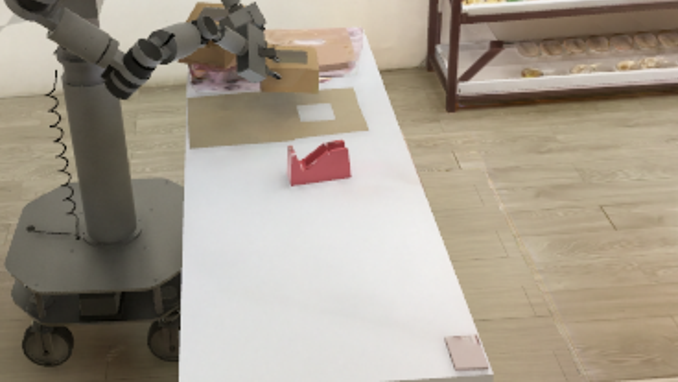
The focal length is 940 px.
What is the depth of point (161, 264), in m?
2.774
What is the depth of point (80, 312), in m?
2.762
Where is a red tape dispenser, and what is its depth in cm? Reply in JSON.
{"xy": [332, 155], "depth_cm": 235.0}
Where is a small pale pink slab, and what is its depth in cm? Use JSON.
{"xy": [474, 358], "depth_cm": 179.5}
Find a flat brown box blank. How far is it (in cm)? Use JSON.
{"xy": [216, 113], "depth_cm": 272.9}
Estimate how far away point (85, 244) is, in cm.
288.9
